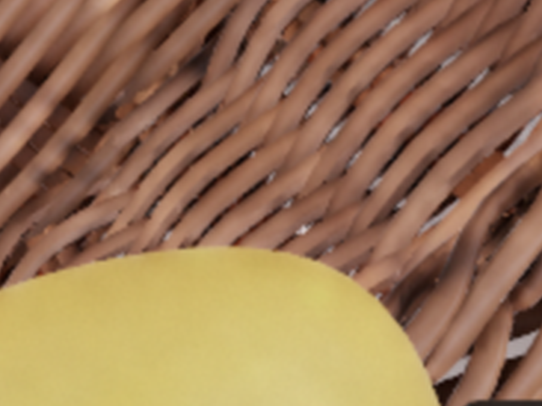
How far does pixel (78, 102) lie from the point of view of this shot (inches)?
8.1
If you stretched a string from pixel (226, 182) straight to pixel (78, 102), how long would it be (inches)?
1.2
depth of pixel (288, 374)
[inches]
3.6
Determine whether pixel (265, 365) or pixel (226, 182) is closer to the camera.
pixel (265, 365)
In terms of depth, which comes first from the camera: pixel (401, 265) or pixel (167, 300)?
pixel (167, 300)
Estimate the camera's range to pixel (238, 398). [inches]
3.5
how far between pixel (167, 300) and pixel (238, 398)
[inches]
0.3
